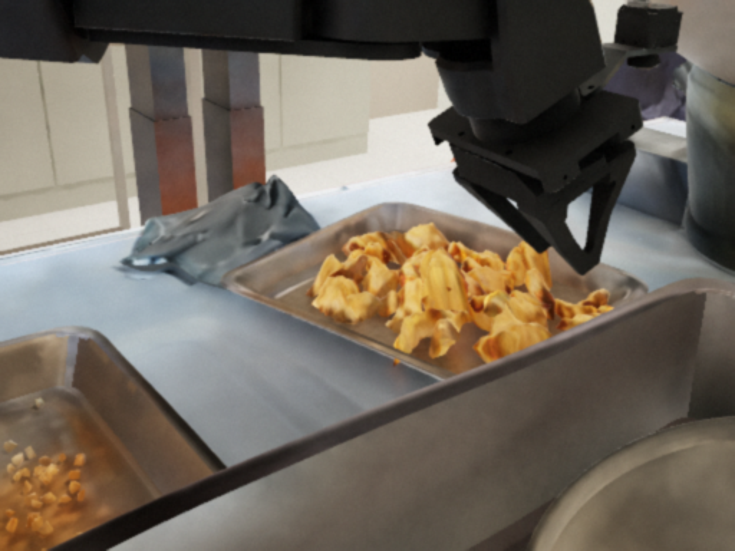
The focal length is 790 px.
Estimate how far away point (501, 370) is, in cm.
40.7
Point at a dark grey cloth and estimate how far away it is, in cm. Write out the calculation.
Position in the image: (218, 225)
Endpoints: (139, 271), (307, 212)
Span in the image = sqrt((307 - 139)^2 + (271 - 212)^2) = 178 px
Physical span: about 17.8 cm
Depth = focal length * physical span / span in the image = 790 * 17.8 / 178 = 79.0 cm
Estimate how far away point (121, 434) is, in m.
0.483
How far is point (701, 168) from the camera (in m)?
0.746
